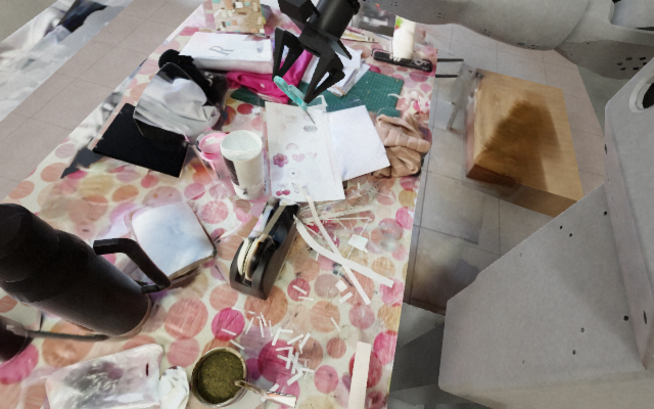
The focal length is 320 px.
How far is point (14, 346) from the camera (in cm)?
53.4
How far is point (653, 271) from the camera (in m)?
0.176
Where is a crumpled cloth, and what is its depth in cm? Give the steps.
Position in the image: (189, 114)
Edge pixels: (148, 139), (200, 86)
Apparent size = √((200 - 148)² + (139 - 86)²) = 74 px
Actual size ≈ 19.0 cm
Distance = focal length · actual size / apparent size = 320 · 19.0 / 74 = 82.2 cm
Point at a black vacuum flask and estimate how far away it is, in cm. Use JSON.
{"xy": [72, 299], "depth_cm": 40.2}
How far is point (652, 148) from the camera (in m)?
0.201
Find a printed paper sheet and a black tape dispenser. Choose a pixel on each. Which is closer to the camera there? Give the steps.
Printed paper sheet: pixel (282, 126), depth ≈ 84.1 cm
Black tape dispenser: pixel (263, 250), depth ≈ 56.9 cm
Compare the depths: 56.9 < 84.1
Answer: black tape dispenser
